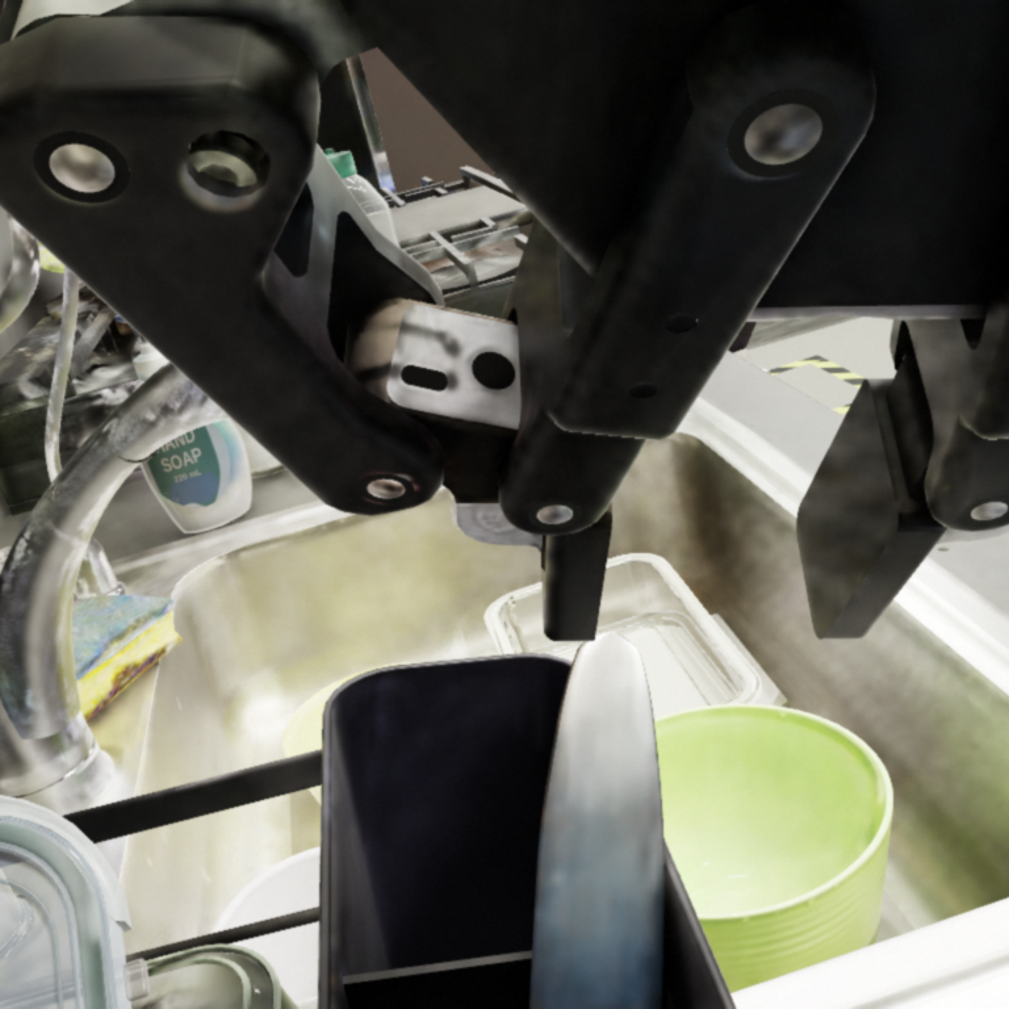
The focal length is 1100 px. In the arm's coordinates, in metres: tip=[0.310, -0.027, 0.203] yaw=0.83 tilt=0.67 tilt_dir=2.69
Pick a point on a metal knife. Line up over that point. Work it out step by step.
Metal knife: pixel (622, 916)
Where the gripper would land: below the image
Gap right in the image ~ -0.021 m
Gap up in the image ~ -0.014 m (measured in the arm's xy plane; from this camera angle, the point appears above the landing spot)
Image right, in the arm's axes = (cos(yaw), sin(yaw)) = (cos(0.83), sin(0.83)) = (0.675, 0.738)
Image up, in the arm's axes = (-sin(yaw), cos(yaw)) = (-0.738, 0.675)
Move = gap right * image right + gap up * image up = -0.021 * (0.675, 0.738) + (-0.014) * (-0.738, 0.675) = (-0.004, -0.025) m
Target = tip + move = (0.310, -0.027) + (-0.004, -0.025) = (0.306, -0.052) m
Distance to move = sqrt((-0.004)**2 + (-0.025)**2) = 0.025 m
Lined up before the move (within 0.02 m)? 0.025 >= 0.02, so no
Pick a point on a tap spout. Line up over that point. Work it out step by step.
Tap spout: pixel (172, 410)
Where the gripper would land: below the image
Gap right in the image ~ -0.151 m
Gap up in the image ~ 0.233 m
Image right, in the arm's axes = (cos(yaw), sin(yaw)) = (cos(0.83), sin(0.83)) = (0.675, 0.738)
Image up, in the arm's axes = (-sin(yaw), cos(yaw)) = (-0.738, 0.675)
Move = gap right * image right + gap up * image up = -0.151 * (0.675, 0.738) + 0.233 * (-0.738, 0.675) = (-0.274, 0.046) m
Target = tip + move = (0.310, -0.027) + (-0.274, 0.046) = (0.036, 0.019) m
Distance to move = sqrt((-0.274)**2 + 0.046**2) = 0.278 m
Lined up before the move (within 0.02 m)? 0.278 >= 0.02, so no
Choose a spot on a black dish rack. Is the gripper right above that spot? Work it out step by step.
Black dish rack: pixel (135, 807)
Where the gripper would land: below the image
Gap right in the image ~ -0.136 m
Gap up in the image ~ 0.073 m
Image right, in the arm's axes = (cos(yaw), sin(yaw)) = (cos(0.83), sin(0.83)) = (0.675, 0.738)
Image up, in the arm's axes = (-sin(yaw), cos(yaw)) = (-0.738, 0.675)
Move = gap right * image right + gap up * image up = -0.136 * (0.675, 0.738) + 0.073 * (-0.738, 0.675) = (-0.146, -0.051) m
Target = tip + move = (0.310, -0.027) + (-0.146, -0.051) = (0.164, -0.078) m
Distance to move = sqrt((-0.146)**2 + (-0.051)**2) = 0.155 m
Lined up (within 0.02 m)? 0.155 >= 0.02, so no
